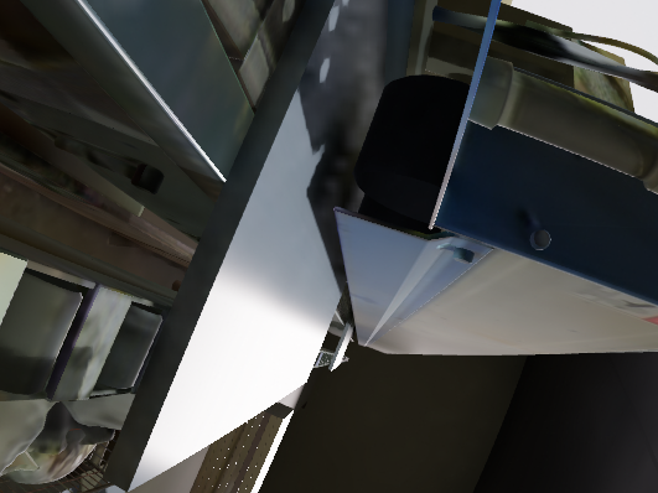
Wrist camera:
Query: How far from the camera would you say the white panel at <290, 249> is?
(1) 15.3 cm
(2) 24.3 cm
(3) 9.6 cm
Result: 2
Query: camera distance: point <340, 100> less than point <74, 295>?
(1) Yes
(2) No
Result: 2
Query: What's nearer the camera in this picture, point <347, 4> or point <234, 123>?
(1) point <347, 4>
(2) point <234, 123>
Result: 2
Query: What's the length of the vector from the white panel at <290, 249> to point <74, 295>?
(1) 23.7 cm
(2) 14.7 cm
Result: 2
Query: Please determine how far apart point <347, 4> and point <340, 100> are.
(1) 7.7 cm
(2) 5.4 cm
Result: 2
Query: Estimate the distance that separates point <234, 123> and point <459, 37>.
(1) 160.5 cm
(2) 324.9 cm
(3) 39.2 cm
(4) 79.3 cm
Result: 3
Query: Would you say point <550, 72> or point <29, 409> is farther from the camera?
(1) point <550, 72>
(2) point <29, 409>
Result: 1
